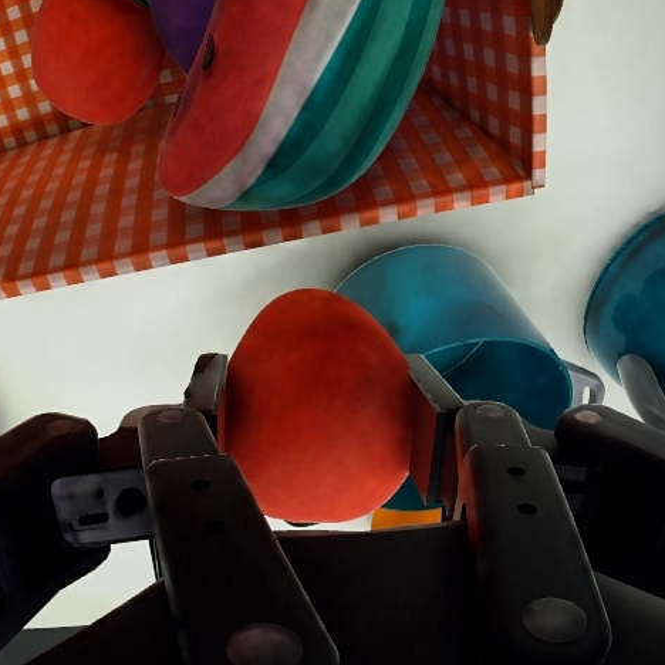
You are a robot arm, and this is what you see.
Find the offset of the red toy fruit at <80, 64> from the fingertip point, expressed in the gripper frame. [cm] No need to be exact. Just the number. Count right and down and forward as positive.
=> -7, -9, 3
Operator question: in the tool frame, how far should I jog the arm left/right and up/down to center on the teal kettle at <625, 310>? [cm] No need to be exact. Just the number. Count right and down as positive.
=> 19, 1
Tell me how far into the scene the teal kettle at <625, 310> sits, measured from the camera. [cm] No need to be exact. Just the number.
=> 26
